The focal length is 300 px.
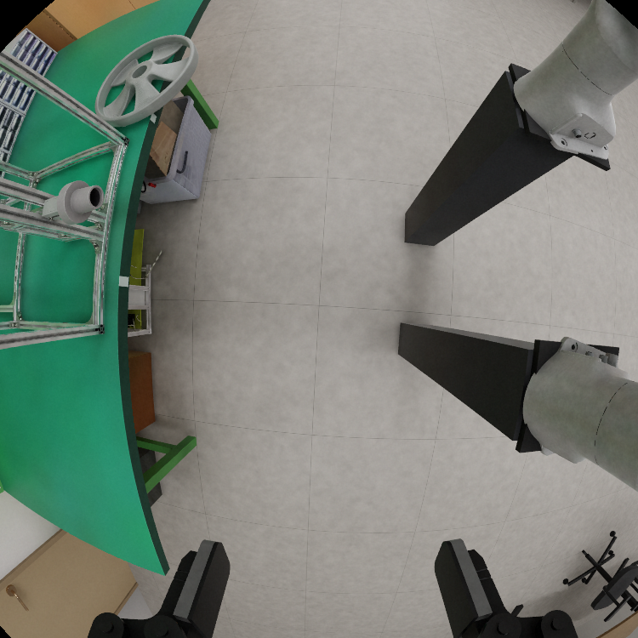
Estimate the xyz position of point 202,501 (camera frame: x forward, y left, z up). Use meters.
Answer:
(1.387, 0.666, -1.010)

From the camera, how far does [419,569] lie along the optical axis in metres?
1.319

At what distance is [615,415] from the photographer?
0.189 m

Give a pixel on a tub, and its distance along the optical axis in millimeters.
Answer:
(173,188), 1158 millimeters

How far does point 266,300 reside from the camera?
1330mm

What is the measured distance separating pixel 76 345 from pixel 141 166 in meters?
0.426

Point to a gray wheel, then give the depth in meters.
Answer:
(144, 90), 0.482 meters

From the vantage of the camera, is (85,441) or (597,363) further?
(85,441)

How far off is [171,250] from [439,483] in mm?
1803

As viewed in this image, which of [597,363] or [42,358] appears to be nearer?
[597,363]

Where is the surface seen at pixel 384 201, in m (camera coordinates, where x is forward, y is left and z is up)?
(1.284, -0.296, 0.542)

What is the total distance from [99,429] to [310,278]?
1.005 m

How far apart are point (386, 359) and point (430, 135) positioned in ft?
3.745

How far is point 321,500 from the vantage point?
4.402 feet

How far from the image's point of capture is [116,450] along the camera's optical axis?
536 mm

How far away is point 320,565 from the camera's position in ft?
4.449

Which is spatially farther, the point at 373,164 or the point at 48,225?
the point at 373,164

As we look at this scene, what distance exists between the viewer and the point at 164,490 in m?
1.403

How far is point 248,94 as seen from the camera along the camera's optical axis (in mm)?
1310
